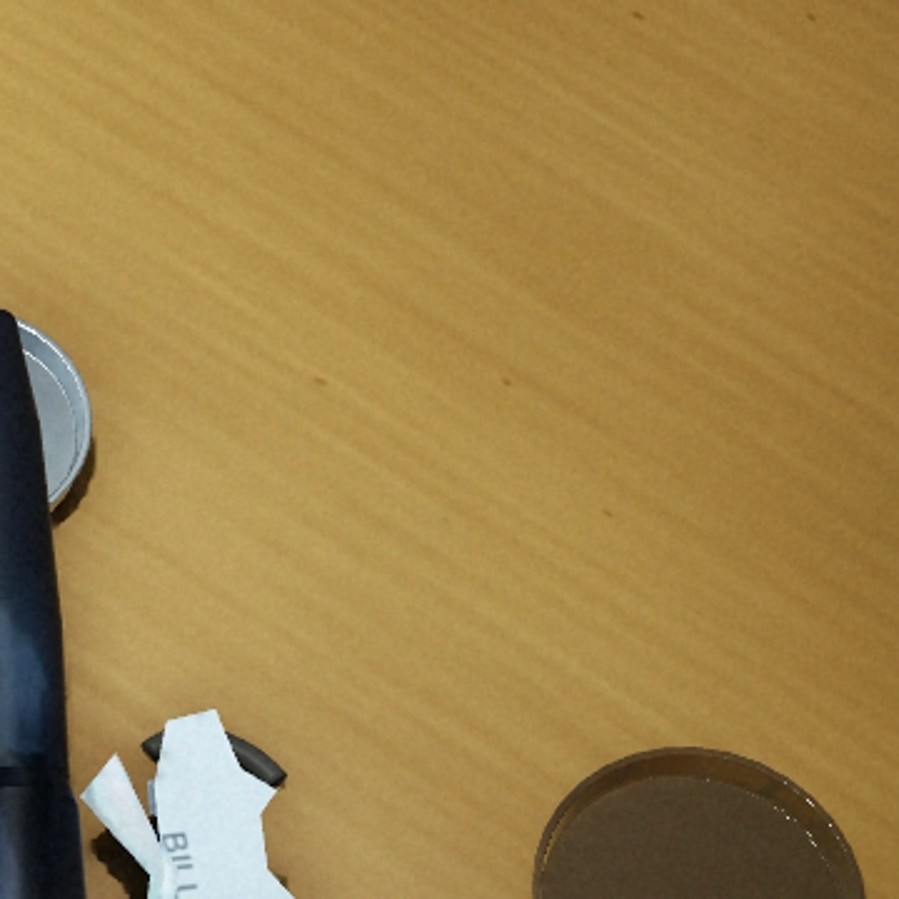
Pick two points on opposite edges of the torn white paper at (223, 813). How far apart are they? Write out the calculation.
Physical span ≈ 2.3 cm
Edges: (144, 866), (266, 785)
Span in the image = √((266 − 144)² + (866 − 785)²) = 146 px
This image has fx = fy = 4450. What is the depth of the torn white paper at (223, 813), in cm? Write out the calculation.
Distance = focal length × physical span ÷ span in the image = 4450 × 2.3 ÷ 146 = 70.1 cm
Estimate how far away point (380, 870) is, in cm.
69.1
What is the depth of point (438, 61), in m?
0.774
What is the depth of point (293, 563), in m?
0.719
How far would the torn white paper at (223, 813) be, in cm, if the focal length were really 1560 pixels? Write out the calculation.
Distance = focal length × physical span ÷ span in the image = 1560 × 2.3 ÷ 146 = 24.6 cm
